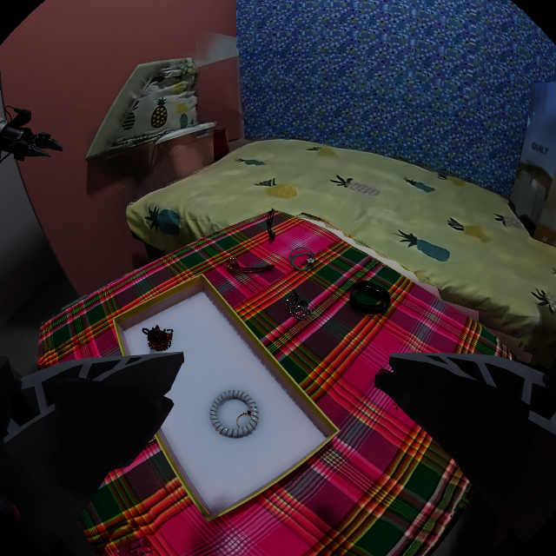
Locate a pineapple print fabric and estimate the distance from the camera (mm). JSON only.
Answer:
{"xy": [149, 88], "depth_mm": 731}

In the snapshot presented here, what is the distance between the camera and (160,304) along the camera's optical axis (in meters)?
0.345

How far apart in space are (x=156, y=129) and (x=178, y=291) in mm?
929

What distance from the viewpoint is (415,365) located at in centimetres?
6.6

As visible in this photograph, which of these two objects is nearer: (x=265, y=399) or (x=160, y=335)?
(x=265, y=399)

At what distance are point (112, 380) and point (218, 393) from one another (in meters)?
0.242

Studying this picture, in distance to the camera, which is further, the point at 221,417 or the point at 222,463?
the point at 221,417

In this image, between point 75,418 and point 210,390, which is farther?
point 210,390

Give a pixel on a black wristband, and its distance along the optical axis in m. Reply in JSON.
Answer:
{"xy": [376, 293], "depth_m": 0.374}

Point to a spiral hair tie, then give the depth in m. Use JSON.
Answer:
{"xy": [244, 429], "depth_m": 0.223}

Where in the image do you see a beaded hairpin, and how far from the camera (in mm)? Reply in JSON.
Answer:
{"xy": [300, 307], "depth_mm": 364}

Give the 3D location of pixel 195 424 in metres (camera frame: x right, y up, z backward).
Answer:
(-0.091, -0.161, -0.233)

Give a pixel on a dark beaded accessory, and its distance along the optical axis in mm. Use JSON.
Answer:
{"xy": [156, 334], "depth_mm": 301}

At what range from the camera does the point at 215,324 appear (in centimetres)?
33.9

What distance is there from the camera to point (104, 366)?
2.28 inches

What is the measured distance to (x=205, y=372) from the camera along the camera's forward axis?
11.15 inches

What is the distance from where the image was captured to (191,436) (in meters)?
0.222

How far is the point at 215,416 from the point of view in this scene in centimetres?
23.4

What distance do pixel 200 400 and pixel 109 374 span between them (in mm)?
243

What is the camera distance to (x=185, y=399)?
0.835ft

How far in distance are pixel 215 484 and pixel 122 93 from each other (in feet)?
3.717

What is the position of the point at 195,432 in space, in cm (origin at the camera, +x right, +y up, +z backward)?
(-8.9, -16.8, -22.6)
